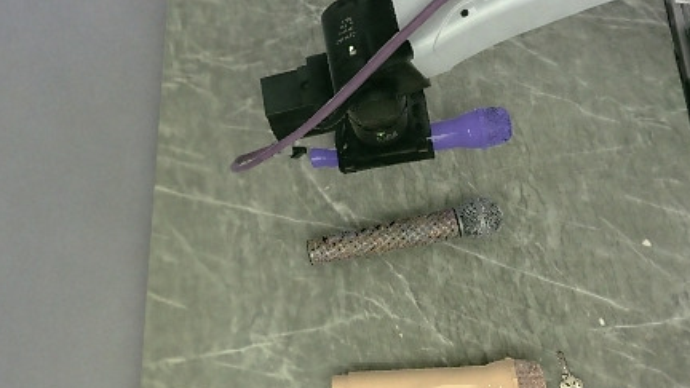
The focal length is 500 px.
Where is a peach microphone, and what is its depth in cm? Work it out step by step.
Position in the image: (489, 385)
Opposite edges: (332, 375), (545, 383)
Span in the image = √((545 − 332)² + (383 − 375)²) = 213 px
Physical span ≈ 23.3 cm
Depth = focal length × physical span ÷ span in the image = 500 × 23.3 ÷ 213 = 54.7 cm
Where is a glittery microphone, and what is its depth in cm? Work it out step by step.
Position in the image: (371, 238)
Opposite edges: (306, 245), (502, 214)
Span in the image = √((502 − 306)² + (245 − 214)²) = 198 px
Physical span ≈ 23.7 cm
Depth = focal length × physical span ÷ span in the image = 500 × 23.7 ÷ 198 = 59.8 cm
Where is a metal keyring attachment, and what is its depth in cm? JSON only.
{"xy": [569, 384], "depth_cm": 56.4}
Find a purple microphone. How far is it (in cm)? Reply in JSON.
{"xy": [481, 125], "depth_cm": 56.0}
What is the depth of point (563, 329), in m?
0.582
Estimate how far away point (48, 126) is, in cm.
52.7
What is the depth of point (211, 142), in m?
0.734
